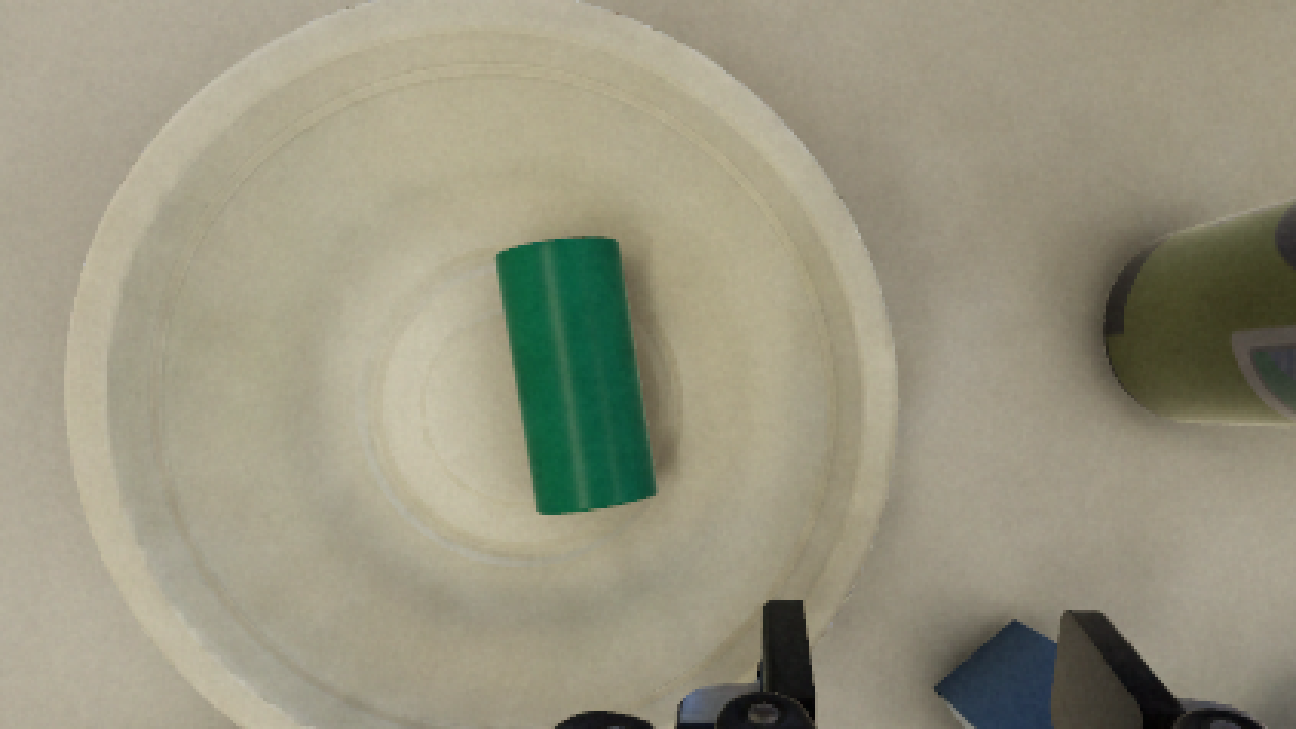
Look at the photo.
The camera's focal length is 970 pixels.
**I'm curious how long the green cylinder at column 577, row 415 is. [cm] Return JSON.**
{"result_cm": 6.0}

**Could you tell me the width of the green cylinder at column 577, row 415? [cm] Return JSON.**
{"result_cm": 2.8}

